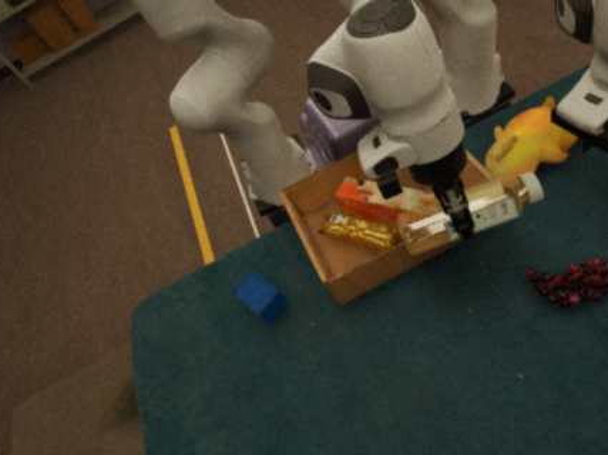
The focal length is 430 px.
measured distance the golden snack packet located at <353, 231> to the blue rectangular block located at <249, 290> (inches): 9.7
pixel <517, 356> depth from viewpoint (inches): 28.5
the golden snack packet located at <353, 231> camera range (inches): 34.9
